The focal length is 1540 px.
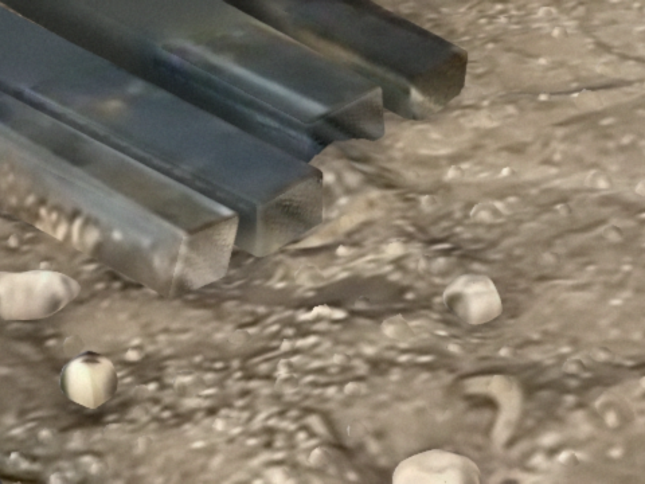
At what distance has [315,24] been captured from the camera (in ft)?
1.735

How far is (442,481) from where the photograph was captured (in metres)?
0.344

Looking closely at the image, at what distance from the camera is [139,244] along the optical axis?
426 millimetres

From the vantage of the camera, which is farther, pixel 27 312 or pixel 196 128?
pixel 196 128

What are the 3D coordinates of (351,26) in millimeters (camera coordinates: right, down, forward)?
(10, -74, 527)

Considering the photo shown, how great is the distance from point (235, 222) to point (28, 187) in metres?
0.069

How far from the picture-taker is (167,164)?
451 mm

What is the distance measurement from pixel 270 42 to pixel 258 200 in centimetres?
10.2

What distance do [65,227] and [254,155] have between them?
0.059 meters

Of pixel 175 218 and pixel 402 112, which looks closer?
pixel 175 218

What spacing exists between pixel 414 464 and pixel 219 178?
12.5 centimetres

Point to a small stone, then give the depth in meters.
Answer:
[39,291], 0.410 meters

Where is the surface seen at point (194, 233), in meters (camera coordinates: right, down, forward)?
(-0.035, -0.002, 0.418)

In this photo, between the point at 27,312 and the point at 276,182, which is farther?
the point at 276,182

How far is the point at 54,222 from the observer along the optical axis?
1.466 ft

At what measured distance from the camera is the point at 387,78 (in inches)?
19.97

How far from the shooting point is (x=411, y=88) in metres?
0.499

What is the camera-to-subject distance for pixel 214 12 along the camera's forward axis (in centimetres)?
53.7
